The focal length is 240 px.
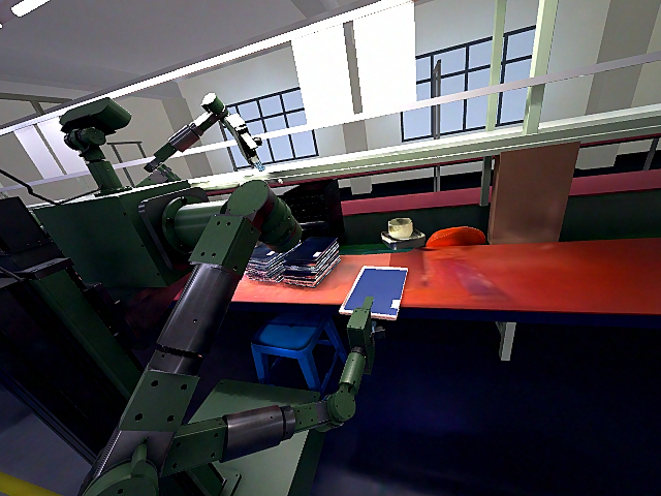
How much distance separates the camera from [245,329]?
73.25 inches

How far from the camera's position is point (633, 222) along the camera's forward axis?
94.8cm

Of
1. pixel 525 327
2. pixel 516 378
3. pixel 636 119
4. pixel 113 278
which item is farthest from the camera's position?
pixel 525 327

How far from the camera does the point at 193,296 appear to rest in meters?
0.33

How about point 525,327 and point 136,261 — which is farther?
point 525,327

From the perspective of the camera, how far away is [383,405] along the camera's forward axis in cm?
113.2

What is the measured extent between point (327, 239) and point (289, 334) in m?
0.46

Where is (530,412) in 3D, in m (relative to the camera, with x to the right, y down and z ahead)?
(0.862, 0.710, 0.975)

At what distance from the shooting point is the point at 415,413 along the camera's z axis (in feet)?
3.51

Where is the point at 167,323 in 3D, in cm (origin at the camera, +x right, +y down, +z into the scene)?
(-21.2, 10.1, 32.4)

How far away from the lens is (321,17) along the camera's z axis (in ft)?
4.78

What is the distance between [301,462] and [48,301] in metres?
0.82

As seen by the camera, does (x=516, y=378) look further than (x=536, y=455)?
Yes

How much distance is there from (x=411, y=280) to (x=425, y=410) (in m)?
0.68

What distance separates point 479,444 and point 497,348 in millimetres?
540

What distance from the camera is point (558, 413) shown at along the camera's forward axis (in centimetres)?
95.0

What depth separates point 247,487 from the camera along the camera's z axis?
0.75 metres
